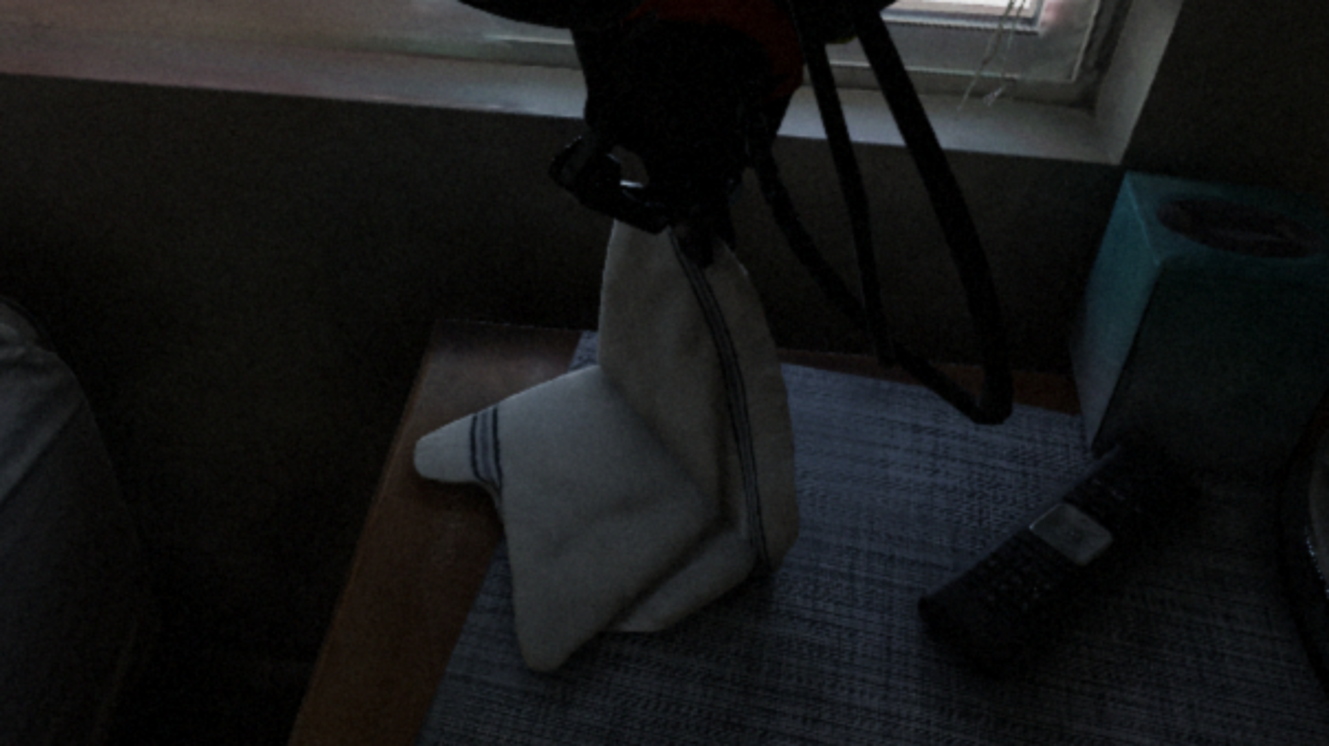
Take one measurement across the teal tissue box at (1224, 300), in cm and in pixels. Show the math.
Real span ≈ 16.9 cm
Edges: (1199, 466), (1242, 184)
Apparent span = √((1242 - 1199)² + (466 - 184)²) = 285 px
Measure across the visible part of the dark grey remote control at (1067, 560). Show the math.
Real span ≈ 4.7 cm
Edges: (1030, 516), (1090, 587)
Apparent span = √((1090 - 1030)² + (587 - 516)²) = 93 px
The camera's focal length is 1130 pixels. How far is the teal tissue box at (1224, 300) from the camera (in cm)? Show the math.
Distance from the camera = focal length · real span / apparent span = 1130 · 16.9 / 285 = 67.0 cm
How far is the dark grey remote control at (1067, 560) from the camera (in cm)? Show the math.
Distance from the camera = focal length · real span / apparent span = 1130 · 4.7 / 93 = 57.1 cm
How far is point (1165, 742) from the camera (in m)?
0.538
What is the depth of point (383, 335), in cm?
89.8
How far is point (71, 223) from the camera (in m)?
0.862
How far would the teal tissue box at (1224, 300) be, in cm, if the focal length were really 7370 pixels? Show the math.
Distance from the camera = focal length · real span / apparent span = 7370 · 16.9 / 285 = 437.0 cm
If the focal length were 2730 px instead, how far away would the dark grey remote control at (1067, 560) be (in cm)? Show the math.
Distance from the camera = focal length · real span / apparent span = 2730 · 4.7 / 93 = 138.0 cm
